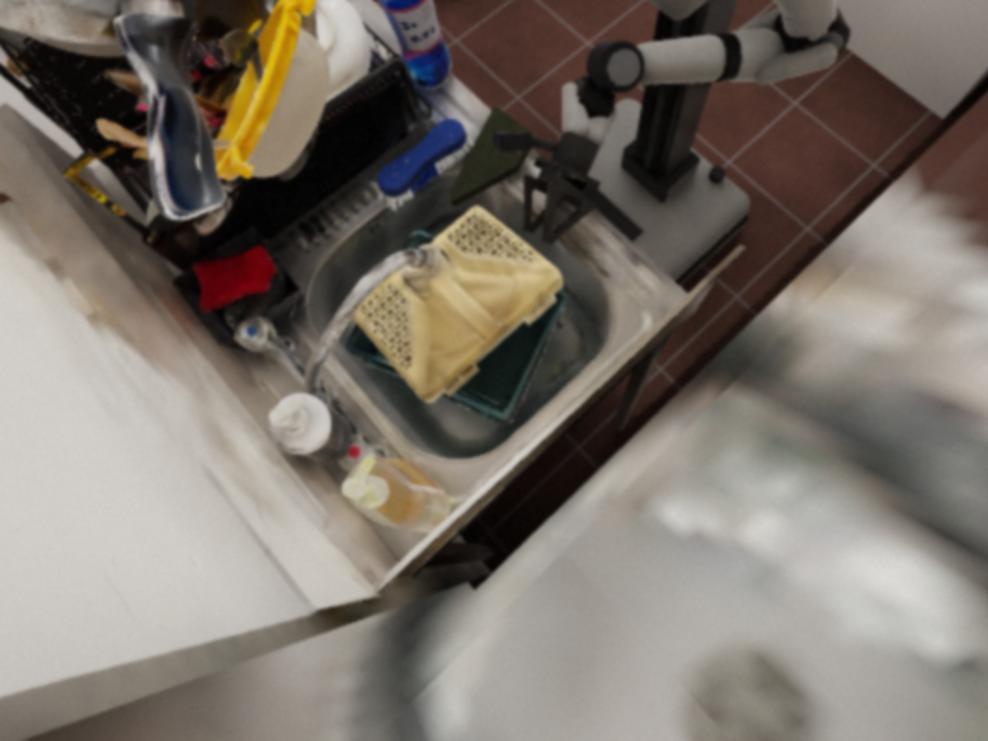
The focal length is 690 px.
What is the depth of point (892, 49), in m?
2.06
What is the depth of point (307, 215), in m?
1.03
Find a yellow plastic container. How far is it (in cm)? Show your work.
Position in the image: (466, 278)
Edges: (388, 362), (524, 241)
Span in the image = sqrt((524 - 388)**2 + (362 - 241)**2) = 182 px
True span ~ 24.6 cm
Distance from the camera = focal length * true span / span in the image = 690 * 24.6 / 182 = 93.3 cm
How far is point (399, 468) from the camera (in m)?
0.77
